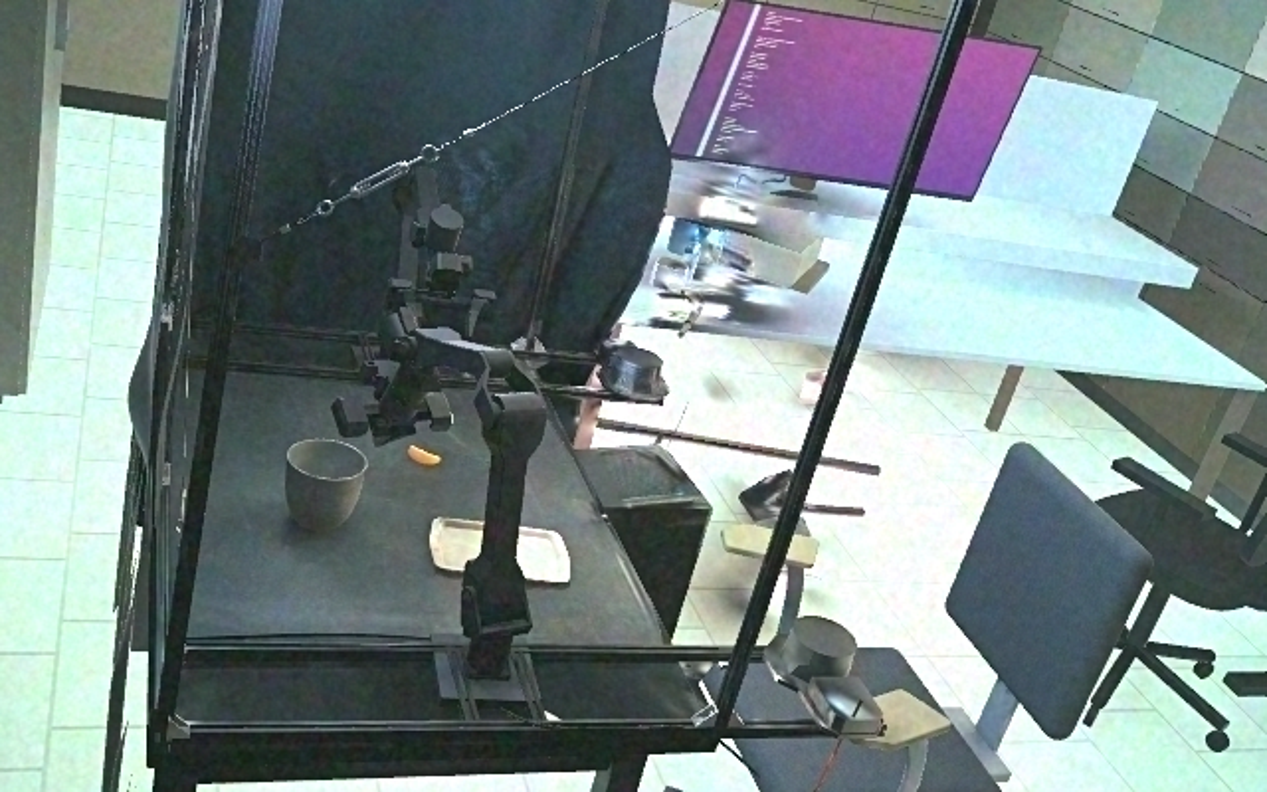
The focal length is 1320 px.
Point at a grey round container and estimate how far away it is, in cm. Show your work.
Location: (327, 472)
Edges: (326, 439), (326, 530)
Apparent size = 530 - 439 = 91 px
Actual size ≈ 15.0 cm
Depth = focal length · actual size / apparent size = 1320 · 15.0 / 91 = 217.6 cm
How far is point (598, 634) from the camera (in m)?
2.012
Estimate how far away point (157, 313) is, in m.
2.198
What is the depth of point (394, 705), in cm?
175.7
